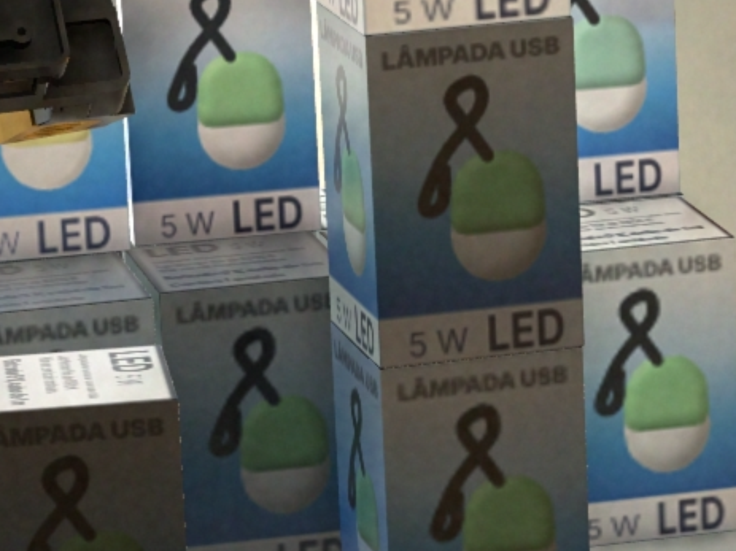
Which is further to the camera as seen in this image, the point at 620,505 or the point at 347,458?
the point at 620,505

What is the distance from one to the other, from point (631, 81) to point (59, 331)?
211 mm

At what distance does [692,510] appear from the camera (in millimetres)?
1500

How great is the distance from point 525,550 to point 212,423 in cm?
12.7

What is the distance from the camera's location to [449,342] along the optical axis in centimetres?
135.6

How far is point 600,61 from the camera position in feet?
5.003

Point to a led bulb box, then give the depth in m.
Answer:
[420,108], 1.338 m

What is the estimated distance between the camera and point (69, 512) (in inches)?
52.44

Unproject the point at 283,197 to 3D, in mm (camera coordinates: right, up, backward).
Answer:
(-26, 24, -1509)

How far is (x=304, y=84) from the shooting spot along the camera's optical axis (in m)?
1.502

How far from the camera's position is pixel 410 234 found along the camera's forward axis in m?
1.345

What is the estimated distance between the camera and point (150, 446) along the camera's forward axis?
52.38 inches

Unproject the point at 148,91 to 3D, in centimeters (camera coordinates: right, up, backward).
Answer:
(-6.8, 5.7, -149.3)

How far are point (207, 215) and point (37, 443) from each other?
0.639 ft

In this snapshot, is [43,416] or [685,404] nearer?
[43,416]

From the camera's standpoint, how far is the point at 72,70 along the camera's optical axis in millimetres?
1203

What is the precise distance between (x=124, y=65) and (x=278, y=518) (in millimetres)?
296
